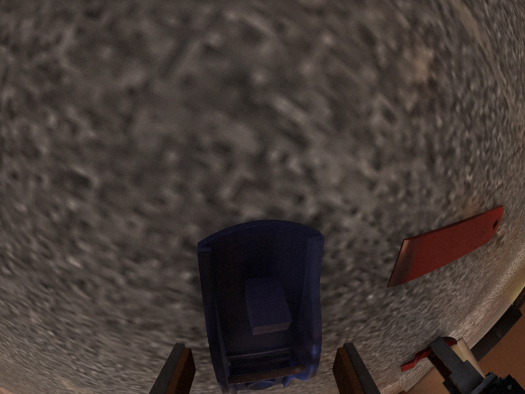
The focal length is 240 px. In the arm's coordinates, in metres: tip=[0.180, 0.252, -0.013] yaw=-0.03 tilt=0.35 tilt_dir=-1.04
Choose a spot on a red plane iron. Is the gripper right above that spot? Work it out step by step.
Red plane iron: pixel (456, 241)
Where the gripper would land: (257, 333)
Offset right in the picture: about 0.117 m
Offset up in the picture: about 0.029 m
Picture right, in the arm's axes = (cos(yaw), sin(yaw)) = (cos(-0.03), sin(-0.03)) = (1.000, -0.030)
Picture up, in the arm's axes = (-sin(yaw), cos(yaw)) = (0.030, 1.000)
Move = offset right * picture right + offset up * picture up = 0.117 * (1.000, -0.030) + 0.029 * (0.030, 1.000) = (0.118, 0.025) m
Target = tip + move = (0.180, 0.252) + (0.118, 0.025) = (0.298, 0.277) m
Distance to move = sqrt(0.118^2 + 0.025^2) = 0.121 m
Lined up (within 0.02 m)? 0.121 >= 0.02, so no
